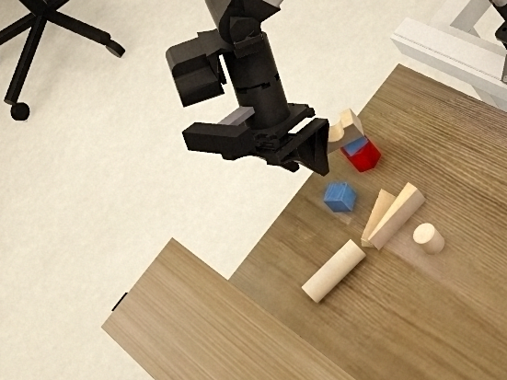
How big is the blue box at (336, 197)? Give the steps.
Real size ~ 4.4 cm
Edges: (324, 197), (355, 197)
Size in the image = 355 - 324 = 31 px
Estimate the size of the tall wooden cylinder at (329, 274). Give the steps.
Real size ~ 8.8 cm
Edges: (309, 295), (358, 246)
Size in the image = sqrt((358 - 309)**2 + (295 - 246)**2) = 69 px
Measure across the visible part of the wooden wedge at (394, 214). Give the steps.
Real size ~ 9.1 cm
Edges: (370, 242), (418, 189)
Size in the image = sqrt((418 - 370)**2 + (242 - 189)**2) = 72 px
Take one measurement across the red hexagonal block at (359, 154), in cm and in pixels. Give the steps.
Real size ~ 3.7 cm
Edges: (351, 162), (372, 144)
Size in the image = sqrt((372 - 351)**2 + (162 - 144)**2) = 28 px
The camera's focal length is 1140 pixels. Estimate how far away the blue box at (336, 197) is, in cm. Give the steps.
Depth = focal length * real size / size in the image = 1140 * 4.4 / 31 = 161.8 cm
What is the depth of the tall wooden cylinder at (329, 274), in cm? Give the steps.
Depth = focal length * real size / size in the image = 1140 * 8.8 / 69 = 145.4 cm
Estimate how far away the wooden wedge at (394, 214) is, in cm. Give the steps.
Depth = focal length * real size / size in the image = 1140 * 9.1 / 72 = 144.1 cm
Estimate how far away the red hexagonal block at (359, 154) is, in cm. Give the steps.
Depth = focal length * real size / size in the image = 1140 * 3.7 / 28 = 150.6 cm
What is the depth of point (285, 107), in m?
1.366
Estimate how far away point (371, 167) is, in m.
1.550
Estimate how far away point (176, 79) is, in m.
1.322
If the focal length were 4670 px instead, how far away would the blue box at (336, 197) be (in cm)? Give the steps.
Depth = focal length * real size / size in the image = 4670 * 4.4 / 31 = 662.8 cm
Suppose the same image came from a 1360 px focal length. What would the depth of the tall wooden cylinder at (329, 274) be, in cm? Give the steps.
Depth = focal length * real size / size in the image = 1360 * 8.8 / 69 = 173.4 cm
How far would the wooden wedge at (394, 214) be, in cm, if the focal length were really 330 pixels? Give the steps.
Depth = focal length * real size / size in the image = 330 * 9.1 / 72 = 41.7 cm
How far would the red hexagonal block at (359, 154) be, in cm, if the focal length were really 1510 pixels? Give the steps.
Depth = focal length * real size / size in the image = 1510 * 3.7 / 28 = 199.5 cm
